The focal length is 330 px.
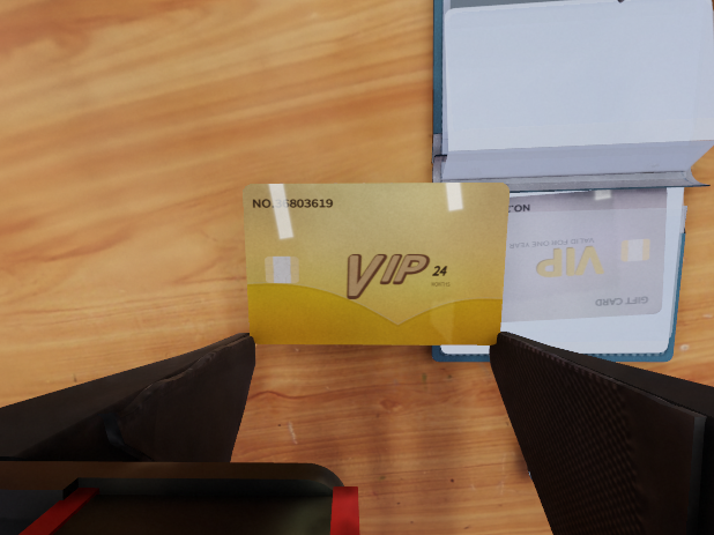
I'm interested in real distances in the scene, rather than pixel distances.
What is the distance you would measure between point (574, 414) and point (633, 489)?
17 mm

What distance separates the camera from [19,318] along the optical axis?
6.46 inches

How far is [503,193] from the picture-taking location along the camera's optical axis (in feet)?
0.35

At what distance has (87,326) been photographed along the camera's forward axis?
16.3 centimetres

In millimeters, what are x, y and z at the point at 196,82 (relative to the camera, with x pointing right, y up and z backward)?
(-70, 81, -147)

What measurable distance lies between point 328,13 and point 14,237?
7.10 inches

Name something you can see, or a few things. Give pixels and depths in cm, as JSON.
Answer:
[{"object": "yellow card", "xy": [448, 273], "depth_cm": 11.1}, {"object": "silver card", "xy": [604, 200], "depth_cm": 13.9}]

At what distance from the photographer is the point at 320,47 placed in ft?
0.47

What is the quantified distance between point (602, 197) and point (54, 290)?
9.99 inches

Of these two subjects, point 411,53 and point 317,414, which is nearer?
point 411,53

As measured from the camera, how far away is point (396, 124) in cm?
14.5

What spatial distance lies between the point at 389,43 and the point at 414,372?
145 mm

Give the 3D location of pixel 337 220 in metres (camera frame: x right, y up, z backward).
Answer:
(-0.006, 0.015, -0.108)

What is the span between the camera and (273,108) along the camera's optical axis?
0.481 feet

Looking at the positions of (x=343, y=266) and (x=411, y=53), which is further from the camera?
(x=411, y=53)

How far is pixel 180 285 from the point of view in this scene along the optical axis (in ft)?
0.52

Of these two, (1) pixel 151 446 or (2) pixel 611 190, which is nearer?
(1) pixel 151 446

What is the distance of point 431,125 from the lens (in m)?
0.14
